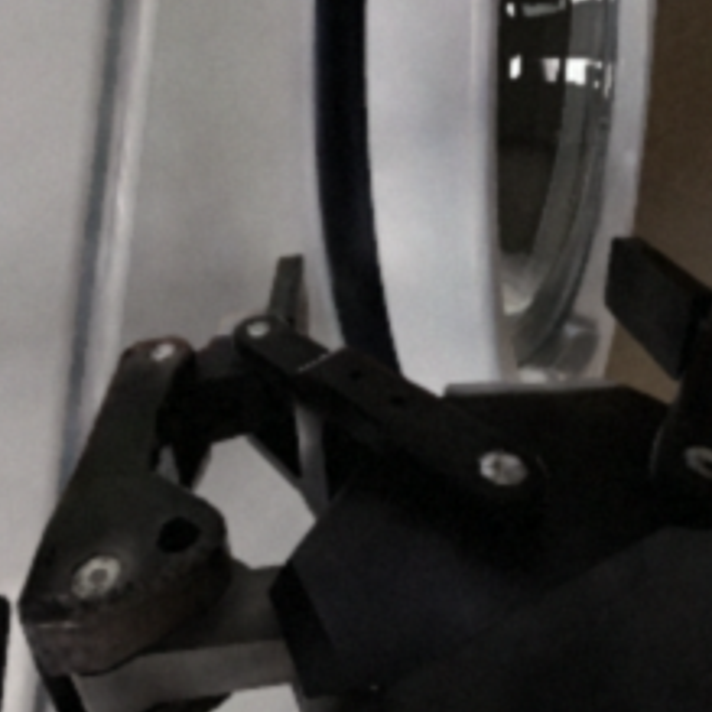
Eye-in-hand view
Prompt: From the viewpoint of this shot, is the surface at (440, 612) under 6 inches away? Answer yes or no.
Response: Yes

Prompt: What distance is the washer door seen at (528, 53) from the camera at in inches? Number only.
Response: 18.5

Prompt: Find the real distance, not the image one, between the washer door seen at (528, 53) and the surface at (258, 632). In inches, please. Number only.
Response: 21.0

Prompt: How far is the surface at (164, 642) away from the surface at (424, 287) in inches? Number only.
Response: 5.8

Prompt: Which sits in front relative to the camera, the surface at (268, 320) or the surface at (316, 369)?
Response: surface at (316, 369)

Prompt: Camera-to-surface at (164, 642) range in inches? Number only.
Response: 2.9

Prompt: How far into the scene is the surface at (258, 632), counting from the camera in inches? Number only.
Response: 2.9

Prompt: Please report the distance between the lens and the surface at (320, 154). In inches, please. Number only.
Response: 7.5

